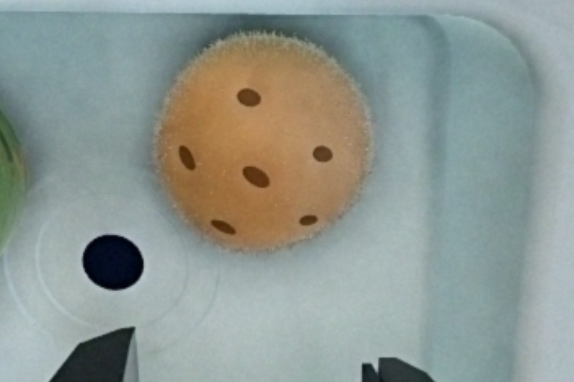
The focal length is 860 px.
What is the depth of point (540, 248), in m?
0.19
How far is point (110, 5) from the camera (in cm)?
17.2
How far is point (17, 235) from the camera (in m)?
0.25
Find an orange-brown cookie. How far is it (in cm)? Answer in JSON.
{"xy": [294, 131], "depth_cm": 20.9}
